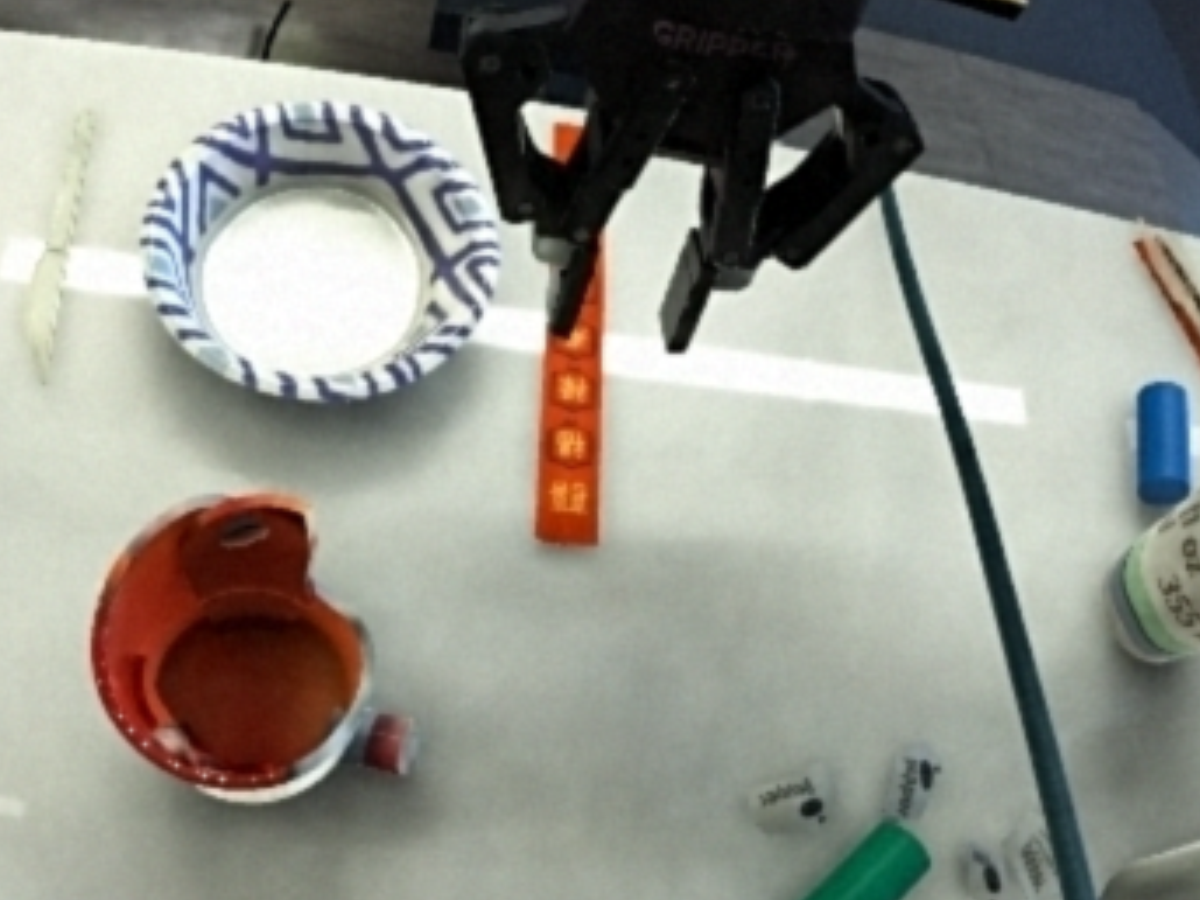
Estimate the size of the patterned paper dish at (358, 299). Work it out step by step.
Real size ≈ 15.0 cm
Edge pixels: (140, 250), (499, 250)
Size in the image = 499 − 140 = 359 px
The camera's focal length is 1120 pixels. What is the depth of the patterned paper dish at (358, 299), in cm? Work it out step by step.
Distance = focal length × real size / size in the image = 1120 × 15.0 / 359 = 46.8 cm
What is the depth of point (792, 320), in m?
0.531
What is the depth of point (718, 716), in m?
0.421
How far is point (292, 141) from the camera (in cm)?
50.1
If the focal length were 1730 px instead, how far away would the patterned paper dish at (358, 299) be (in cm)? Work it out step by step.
Distance = focal length × real size / size in the image = 1730 × 15.0 / 359 = 72.3 cm
